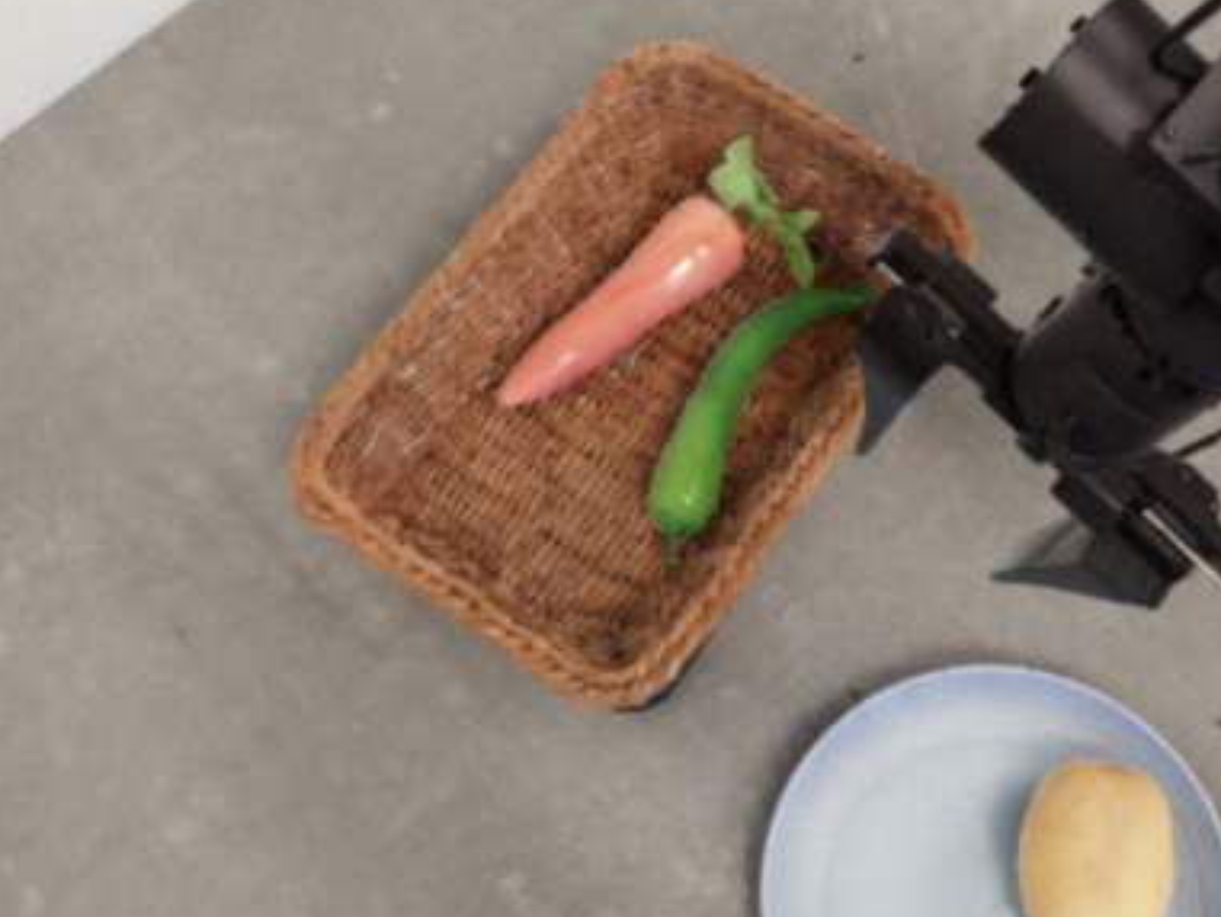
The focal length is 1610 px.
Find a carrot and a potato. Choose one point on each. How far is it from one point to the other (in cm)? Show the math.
Carrot: at (693, 229), depth ≈ 73.6 cm
Potato: at (1084, 841), depth ≈ 63.1 cm
Difference across the image ≈ 30.4 cm
Depth difference = 73.6 - 63.1 = 10.5 cm
Distance = √(difference across the image² + depth difference²) = √(30.4² + 10.5²) = 32.2 cm
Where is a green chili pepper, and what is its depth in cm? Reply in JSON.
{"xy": [709, 424], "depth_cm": 70.8}
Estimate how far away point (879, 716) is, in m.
0.697
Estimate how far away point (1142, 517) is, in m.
0.564
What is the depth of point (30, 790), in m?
0.710
